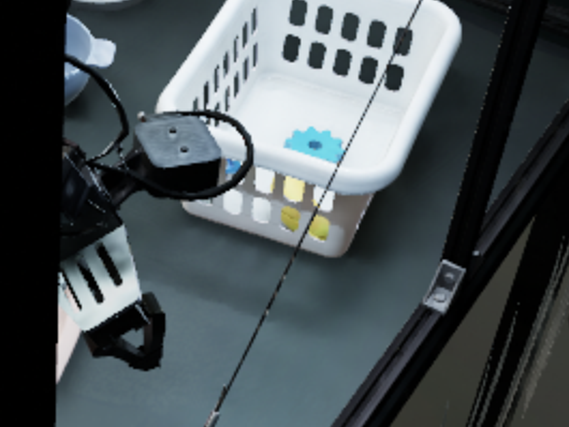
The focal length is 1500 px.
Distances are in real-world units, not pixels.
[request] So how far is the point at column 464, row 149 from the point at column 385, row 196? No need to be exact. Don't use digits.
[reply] Eleven centimetres.
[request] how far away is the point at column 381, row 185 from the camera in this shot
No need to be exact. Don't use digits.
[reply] One hundred eighteen centimetres.
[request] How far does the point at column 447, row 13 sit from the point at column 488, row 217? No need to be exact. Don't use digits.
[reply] Nineteen centimetres.
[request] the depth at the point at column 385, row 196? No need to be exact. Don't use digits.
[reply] One hundred thirty-four centimetres.
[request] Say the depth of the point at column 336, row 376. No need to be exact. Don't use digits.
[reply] One hundred sixteen centimetres.
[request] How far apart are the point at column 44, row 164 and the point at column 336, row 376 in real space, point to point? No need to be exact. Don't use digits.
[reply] Seventy-one centimetres.
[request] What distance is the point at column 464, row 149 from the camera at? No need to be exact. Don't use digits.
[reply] One hundred forty centimetres.
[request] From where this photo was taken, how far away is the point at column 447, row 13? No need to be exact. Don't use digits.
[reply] One hundred thirty-five centimetres.
